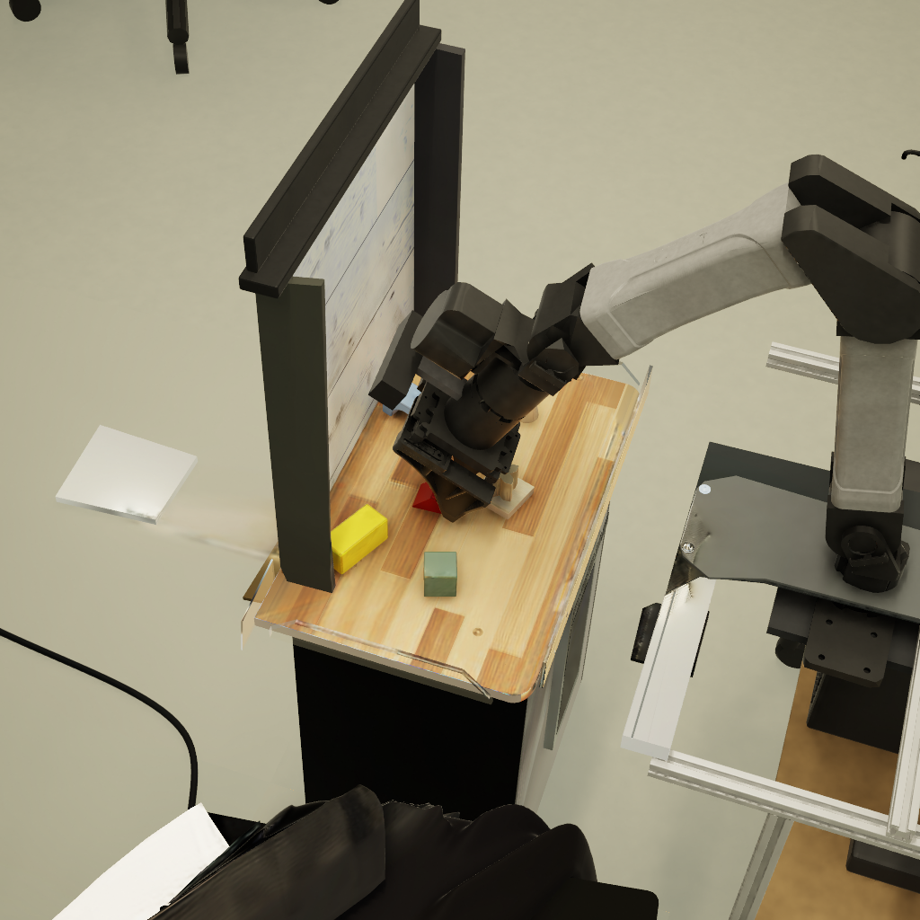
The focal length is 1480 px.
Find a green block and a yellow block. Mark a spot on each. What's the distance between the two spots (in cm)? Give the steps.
Green block: at (439, 582), depth ~ 131.6 cm
Yellow block: at (363, 527), depth ~ 134.6 cm
Difference across the image ~ 8.4 cm
Depth difference = 134.6 - 131.6 = 3.0 cm
Distance = sqrt(difference across the image**2 + depth difference**2) = sqrt(8.4**2 + 3.0**2) = 8.9 cm
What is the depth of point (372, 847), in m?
1.176
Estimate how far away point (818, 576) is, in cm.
132.4
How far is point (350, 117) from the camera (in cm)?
117.6
